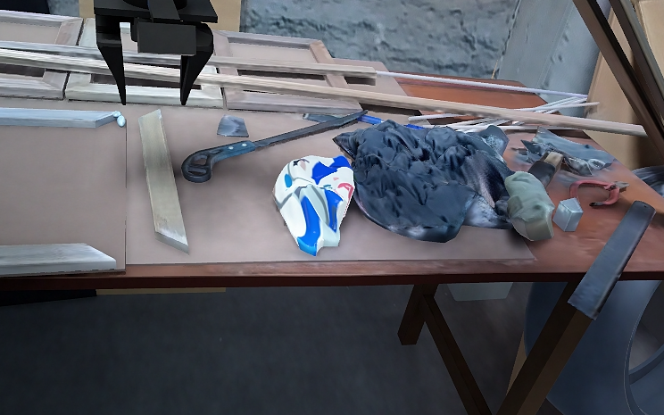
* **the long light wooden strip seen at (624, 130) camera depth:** 39.7 in
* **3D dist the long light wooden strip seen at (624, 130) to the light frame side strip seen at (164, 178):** 31.2 in
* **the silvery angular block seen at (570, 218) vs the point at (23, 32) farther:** the point at (23, 32)
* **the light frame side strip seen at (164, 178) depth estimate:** 25.4 in
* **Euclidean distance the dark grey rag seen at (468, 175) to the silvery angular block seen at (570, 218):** 5.4 in
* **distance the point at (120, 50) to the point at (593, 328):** 37.8 in
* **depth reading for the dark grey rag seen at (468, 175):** 28.2 in
